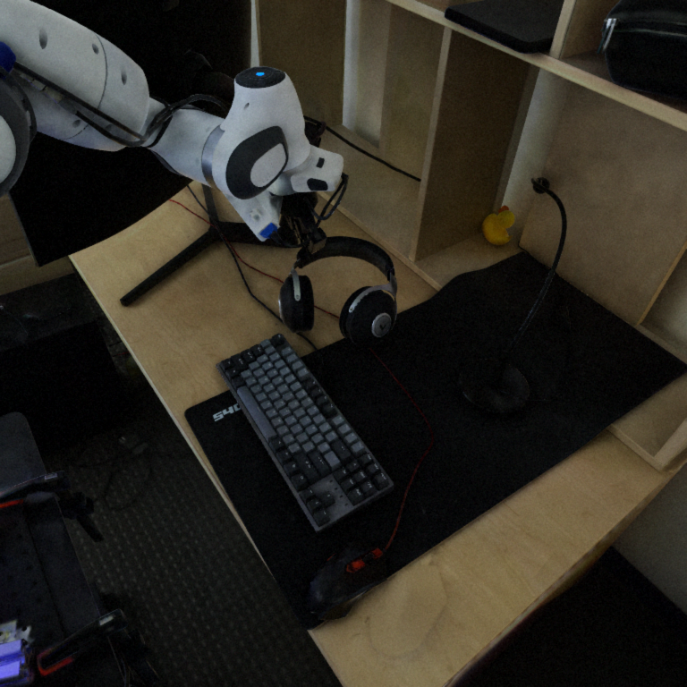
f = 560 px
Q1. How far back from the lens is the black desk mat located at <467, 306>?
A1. 109.5 cm

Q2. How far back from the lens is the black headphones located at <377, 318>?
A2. 95.1 cm

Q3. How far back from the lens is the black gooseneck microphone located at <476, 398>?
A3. 93.6 cm

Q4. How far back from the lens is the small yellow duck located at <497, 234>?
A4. 122.7 cm

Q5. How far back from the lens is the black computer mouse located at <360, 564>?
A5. 73.0 cm

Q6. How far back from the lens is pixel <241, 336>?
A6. 105.2 cm

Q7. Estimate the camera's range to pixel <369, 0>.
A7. 136.0 cm

